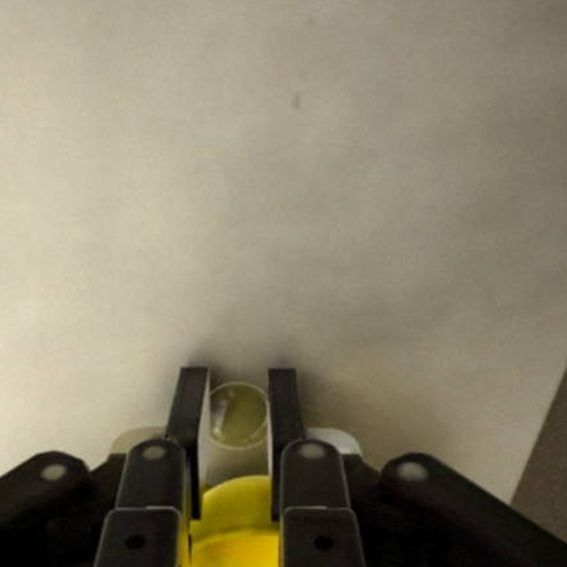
Q: The small translucent round disc seen at (238, 400) nearer to the lens than point (273, 434)? Reply YES or NO.
A: NO.
Q: How far away does point (536, 287) sit from the point where this was shot? Measure in centimetres. Number only.
A: 16.0
Q: Tell me if point (236, 55) is nearer to the camera than 9 centimetres. Reply YES or NO.
A: NO.
Q: depth of point (36, 166)
Measure in centimetres. Number only.
A: 14.4
Q: Give me the direct distance from point (383, 415) to the small translucent round disc seen at (238, 400). Measure in centimetres. Number only.
A: 4.1
Q: Tell which is farther away: point (142, 466) or point (383, 415).
A: point (383, 415)
